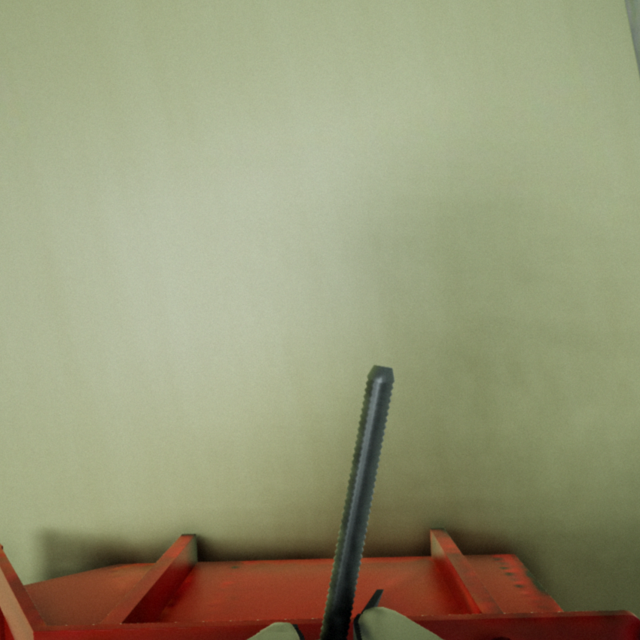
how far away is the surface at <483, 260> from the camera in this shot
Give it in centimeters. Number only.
20.0

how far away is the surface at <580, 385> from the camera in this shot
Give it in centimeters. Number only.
20.0

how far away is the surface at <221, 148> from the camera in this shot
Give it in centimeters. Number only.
20.2

